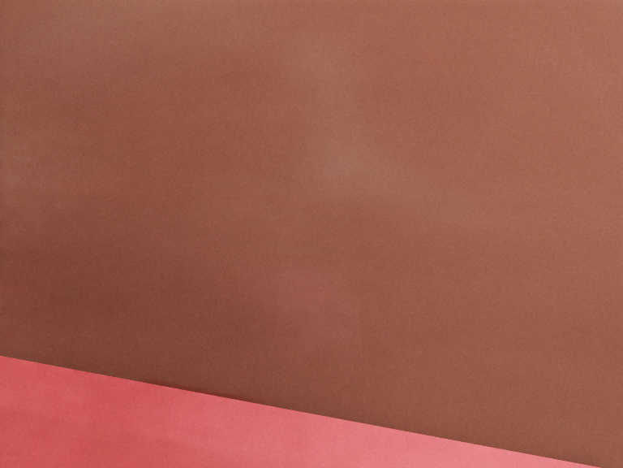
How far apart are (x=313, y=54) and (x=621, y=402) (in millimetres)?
19

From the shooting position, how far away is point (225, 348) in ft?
0.11

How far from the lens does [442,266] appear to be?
0.03m

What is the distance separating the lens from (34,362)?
0.121 ft

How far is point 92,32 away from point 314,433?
2.1 cm

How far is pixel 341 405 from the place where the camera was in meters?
0.03

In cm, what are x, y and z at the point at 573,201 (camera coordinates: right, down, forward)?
(1.0, -0.1, 2.8)

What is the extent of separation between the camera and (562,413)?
31 millimetres

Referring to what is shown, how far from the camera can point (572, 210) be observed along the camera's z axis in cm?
2.8

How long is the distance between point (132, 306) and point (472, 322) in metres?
0.02

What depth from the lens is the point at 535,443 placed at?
0.104 ft

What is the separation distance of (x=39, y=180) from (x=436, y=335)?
0.064 feet

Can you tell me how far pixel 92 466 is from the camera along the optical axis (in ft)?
0.13

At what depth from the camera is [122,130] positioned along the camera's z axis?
0.03 meters

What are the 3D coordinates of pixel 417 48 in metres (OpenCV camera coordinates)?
(0.004, -0.007, 0.028)

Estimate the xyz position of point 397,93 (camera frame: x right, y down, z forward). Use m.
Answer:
(0.003, -0.006, 0.028)
